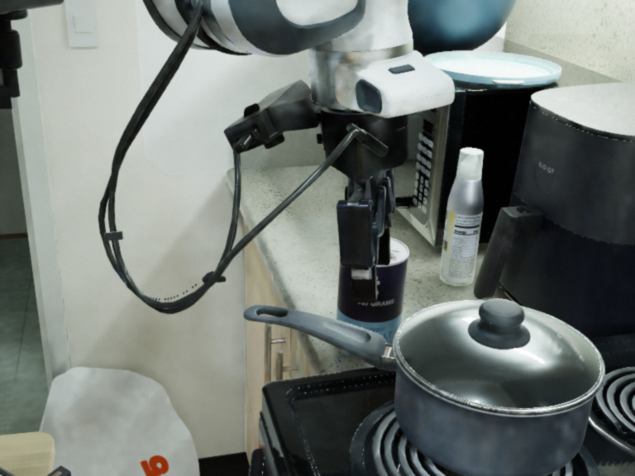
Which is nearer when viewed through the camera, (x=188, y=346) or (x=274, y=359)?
(x=274, y=359)

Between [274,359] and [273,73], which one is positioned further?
[273,73]

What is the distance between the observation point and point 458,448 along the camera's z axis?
0.669 metres

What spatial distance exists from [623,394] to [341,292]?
0.342 m

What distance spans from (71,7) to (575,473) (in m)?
1.182

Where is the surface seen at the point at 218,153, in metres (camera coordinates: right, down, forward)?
(-0.209, -0.179, 1.611)

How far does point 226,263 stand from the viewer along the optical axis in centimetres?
55.5

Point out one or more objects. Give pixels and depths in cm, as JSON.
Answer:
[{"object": "light blue oval tray", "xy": [494, 73], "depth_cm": 124.3}, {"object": "glass lid", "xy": [522, 367], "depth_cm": 66.5}, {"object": "spray bottle", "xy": [460, 230], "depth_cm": 112.4}, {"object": "grey pot", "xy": [444, 429], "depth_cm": 67.1}]

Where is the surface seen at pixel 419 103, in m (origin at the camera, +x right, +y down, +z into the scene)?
(0.077, -0.101, 0.573)

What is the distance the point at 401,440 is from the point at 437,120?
0.581m

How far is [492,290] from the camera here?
3.429ft

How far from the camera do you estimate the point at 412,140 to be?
49.77 inches

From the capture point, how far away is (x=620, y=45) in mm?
1289

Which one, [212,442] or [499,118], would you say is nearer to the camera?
[499,118]

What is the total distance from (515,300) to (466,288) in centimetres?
8.1

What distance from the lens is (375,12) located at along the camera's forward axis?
586 mm

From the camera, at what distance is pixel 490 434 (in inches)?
25.66

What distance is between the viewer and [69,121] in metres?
1.505
